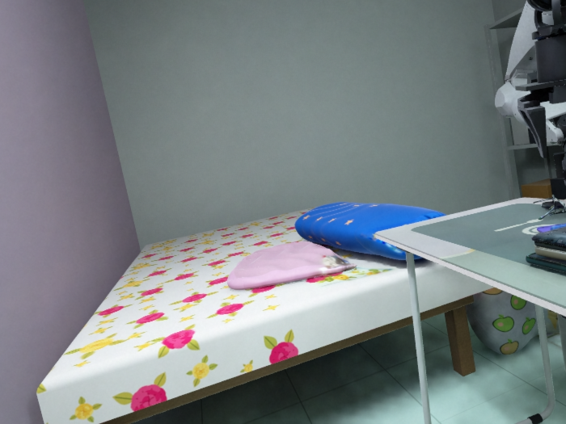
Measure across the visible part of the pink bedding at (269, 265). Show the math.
True span ≈ 33.0 cm
Edges: (230, 273), (336, 253)
Span in pixels = √((336 - 230)² + (273 - 253)²) = 108 px
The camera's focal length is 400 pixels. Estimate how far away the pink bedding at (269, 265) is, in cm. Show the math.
Distance from the camera = focal length · true span / span in pixels = 400 · 33.0 / 108 = 122.2 cm
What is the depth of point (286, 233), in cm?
201.1
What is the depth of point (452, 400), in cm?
114.3
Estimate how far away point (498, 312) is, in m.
1.261
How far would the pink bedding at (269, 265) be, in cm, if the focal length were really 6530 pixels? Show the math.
Distance from the camera = focal length · true span / span in pixels = 6530 · 33.0 / 108 = 1995.3 cm
